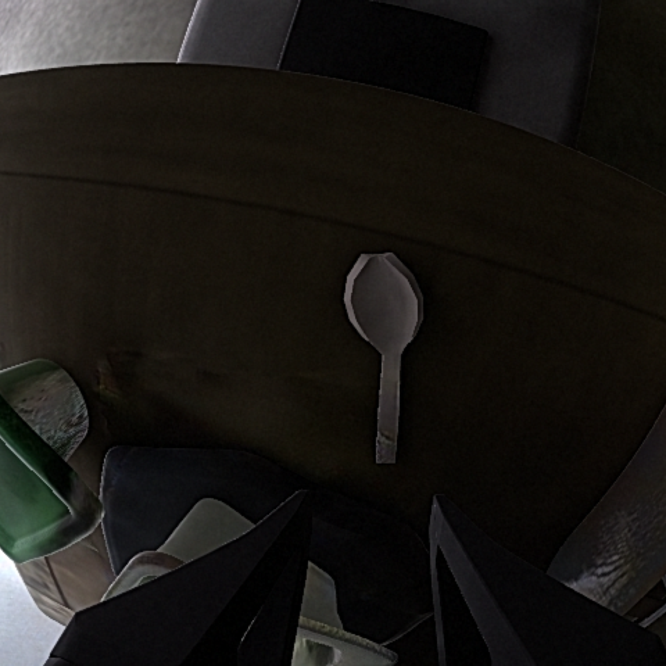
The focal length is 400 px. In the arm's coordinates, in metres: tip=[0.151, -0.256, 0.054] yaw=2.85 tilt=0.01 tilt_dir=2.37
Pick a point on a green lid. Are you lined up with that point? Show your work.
Green lid: at (3, 475)
Where the gripper would land: (373, 377)
Error right in the image ~ -0.189 m
Error up in the image ~ -0.035 m
Image right, in the arm's axes = (cos(yaw), sin(yaw)) = (cos(2.85), sin(2.85)) = (-0.958, 0.287)
Image up, in the arm's axes = (-sin(yaw), cos(yaw)) = (-0.287, -0.958)
Move = error right * image right + error up * image up = -0.189 * (-0.958, 0.287) + (-0.035) * (-0.287, -0.958) = (0.191, -0.021) m
Target = tip + move = (0.151, -0.256) + (0.191, -0.021) = (0.342, -0.277) m
Distance to move = sqrt(0.191**2 + (-0.021)**2) = 0.192 m
Lined up (within 0.02 m)? 0.192 >= 0.02, so no
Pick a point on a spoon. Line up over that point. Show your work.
Spoon: at (373, 285)
Where the gripper would land: (373, 377)
Error right in the image ~ -0.001 m
Error up in the image ~ 0.047 m
Image right, in the arm's axes = (cos(yaw), sin(yaw)) = (cos(2.85), sin(2.85)) = (-0.958, 0.287)
Image up, in the arm's axes = (-sin(yaw), cos(yaw)) = (-0.287, -0.958)
Move = error right * image right + error up * image up = -0.001 * (-0.958, 0.287) + 0.047 * (-0.287, -0.958) = (-0.013, -0.045) m
Target = tip + move = (0.151, -0.256) + (-0.013, -0.045) = (0.138, -0.301) m
Distance to move = sqrt((-0.013)**2 + (-0.045)**2) = 0.047 m
Already lined up (within 0.02 m)? 0.047 >= 0.02, so no
